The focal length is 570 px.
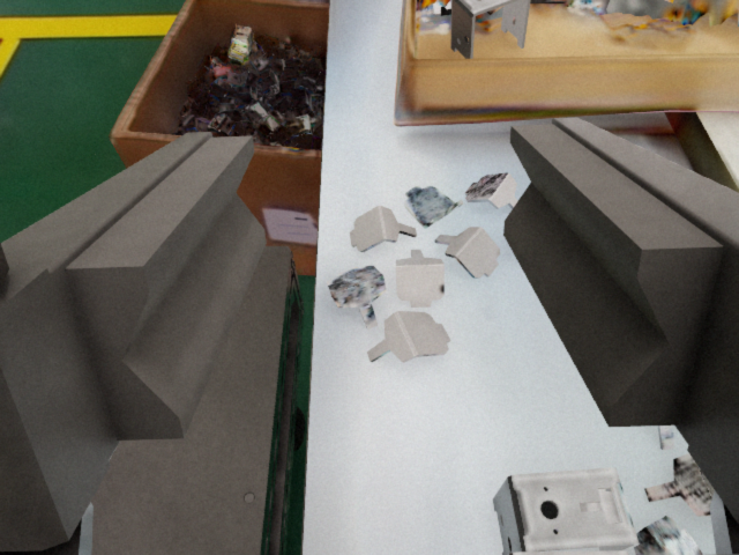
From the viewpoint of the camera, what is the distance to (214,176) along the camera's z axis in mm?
80

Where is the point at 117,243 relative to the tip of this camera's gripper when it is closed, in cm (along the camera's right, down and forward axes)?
(-2.9, 1.4, -5.0)

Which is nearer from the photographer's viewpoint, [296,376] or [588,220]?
[588,220]

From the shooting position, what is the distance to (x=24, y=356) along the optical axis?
48 millimetres

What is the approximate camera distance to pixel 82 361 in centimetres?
5.7

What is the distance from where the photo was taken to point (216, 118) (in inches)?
39.42

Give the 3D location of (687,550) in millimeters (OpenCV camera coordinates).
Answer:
(103, 88, 185)

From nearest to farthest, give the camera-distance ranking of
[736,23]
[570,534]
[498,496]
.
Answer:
[570,534] → [498,496] → [736,23]

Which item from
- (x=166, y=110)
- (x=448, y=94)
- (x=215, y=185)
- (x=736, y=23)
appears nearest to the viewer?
(x=215, y=185)

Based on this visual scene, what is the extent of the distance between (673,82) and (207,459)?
0.474 meters

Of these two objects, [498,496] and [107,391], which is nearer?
[107,391]

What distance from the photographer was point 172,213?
67 millimetres

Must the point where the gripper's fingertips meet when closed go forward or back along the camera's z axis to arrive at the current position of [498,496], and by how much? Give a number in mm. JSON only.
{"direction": "forward", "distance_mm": 81}

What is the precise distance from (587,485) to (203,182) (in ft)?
0.489

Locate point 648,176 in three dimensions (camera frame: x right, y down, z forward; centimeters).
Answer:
(3.4, -1.2, 7.0)

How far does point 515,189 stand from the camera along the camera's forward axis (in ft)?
0.886

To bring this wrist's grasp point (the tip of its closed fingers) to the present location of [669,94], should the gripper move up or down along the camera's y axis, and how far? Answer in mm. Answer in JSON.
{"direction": "up", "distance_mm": 69}

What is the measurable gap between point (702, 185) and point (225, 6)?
1.229 m

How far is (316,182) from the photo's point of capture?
3.019 ft

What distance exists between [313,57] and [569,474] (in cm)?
115.8

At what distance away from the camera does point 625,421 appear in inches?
2.43

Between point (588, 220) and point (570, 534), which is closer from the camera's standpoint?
point (588, 220)

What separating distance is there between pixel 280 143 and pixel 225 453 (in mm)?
609

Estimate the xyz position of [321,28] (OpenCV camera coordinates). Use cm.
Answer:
(-9.5, -49.6, 113.8)

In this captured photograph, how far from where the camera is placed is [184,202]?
0.070 meters

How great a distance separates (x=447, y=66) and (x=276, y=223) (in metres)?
0.787

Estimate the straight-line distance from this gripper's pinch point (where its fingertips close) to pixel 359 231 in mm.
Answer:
153
